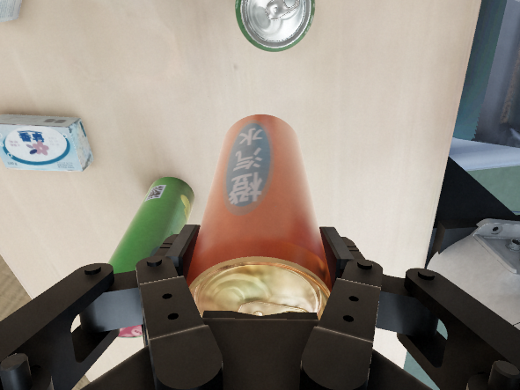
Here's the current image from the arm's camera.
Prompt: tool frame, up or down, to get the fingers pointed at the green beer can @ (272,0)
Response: up

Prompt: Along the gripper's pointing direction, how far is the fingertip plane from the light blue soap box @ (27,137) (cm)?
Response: 25.8 centimeters

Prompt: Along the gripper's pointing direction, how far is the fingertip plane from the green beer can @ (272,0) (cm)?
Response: 13.9 centimeters

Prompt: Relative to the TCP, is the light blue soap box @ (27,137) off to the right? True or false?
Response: false

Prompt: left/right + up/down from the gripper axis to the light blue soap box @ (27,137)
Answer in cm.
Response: left 28.1 centimeters / up 2.7 centimeters

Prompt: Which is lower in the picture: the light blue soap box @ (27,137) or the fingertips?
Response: the fingertips

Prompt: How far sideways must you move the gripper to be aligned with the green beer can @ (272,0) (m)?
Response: right 0.010 meters

